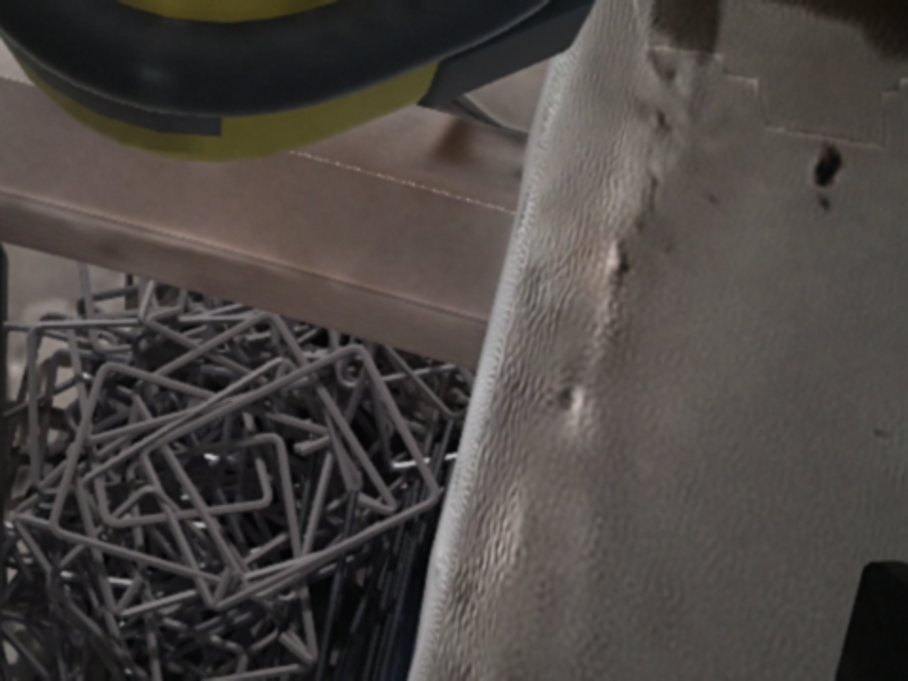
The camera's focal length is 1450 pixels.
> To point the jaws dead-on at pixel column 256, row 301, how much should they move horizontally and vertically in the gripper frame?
left by 0.3 inches, then down by 4.2 inches
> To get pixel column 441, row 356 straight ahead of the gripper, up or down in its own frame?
down
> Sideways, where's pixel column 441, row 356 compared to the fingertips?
right by 1.6 inches
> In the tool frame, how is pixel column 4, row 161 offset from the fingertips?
left by 2.6 inches, then down by 2.4 inches, then forward by 9.0 inches
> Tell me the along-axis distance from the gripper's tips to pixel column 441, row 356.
9.2 inches
